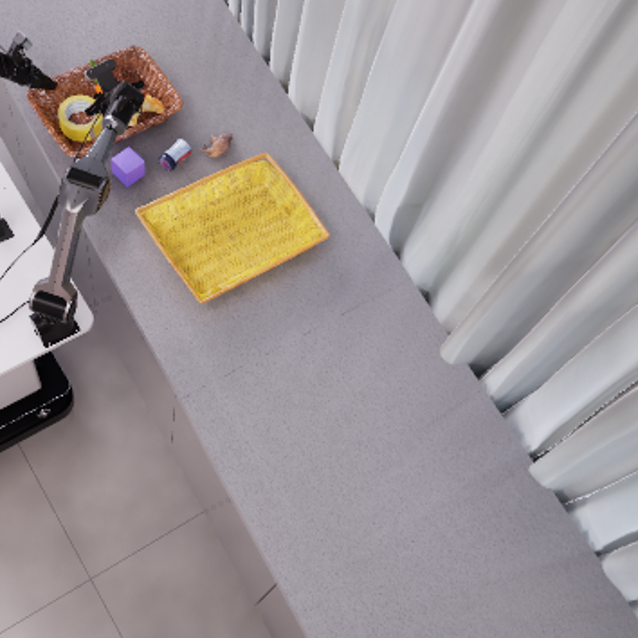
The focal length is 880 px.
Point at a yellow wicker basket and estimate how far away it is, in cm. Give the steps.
Position in the image: (307, 242)
Edges: (166, 258), (298, 189)
Apparent size = √((298 - 166)² + (258 - 189)²) = 149 px
True size ≈ 38.4 cm
Depth = focal length × true size / apparent size = 880 × 38.4 / 149 = 226.8 cm
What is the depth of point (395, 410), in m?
2.06
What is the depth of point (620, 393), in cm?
171.8
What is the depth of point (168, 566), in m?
2.67
